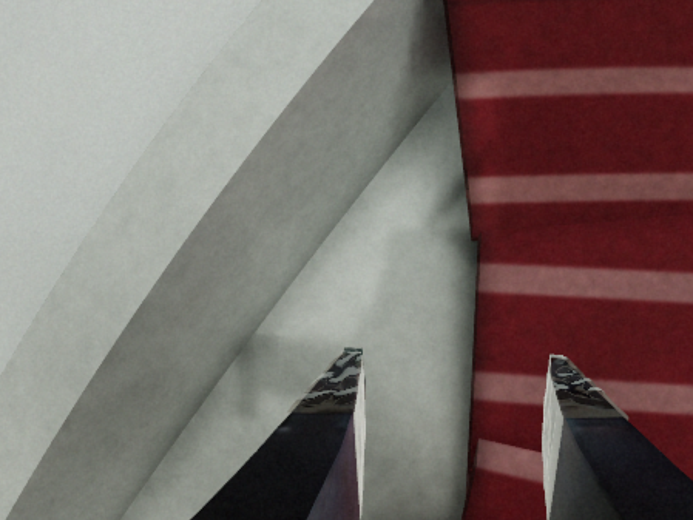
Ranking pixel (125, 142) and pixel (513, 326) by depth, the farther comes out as pixel (125, 142).
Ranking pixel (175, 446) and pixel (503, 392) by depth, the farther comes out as pixel (175, 446).
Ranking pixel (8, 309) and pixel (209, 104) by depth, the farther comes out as pixel (8, 309).
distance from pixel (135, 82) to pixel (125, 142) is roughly 2.1 cm
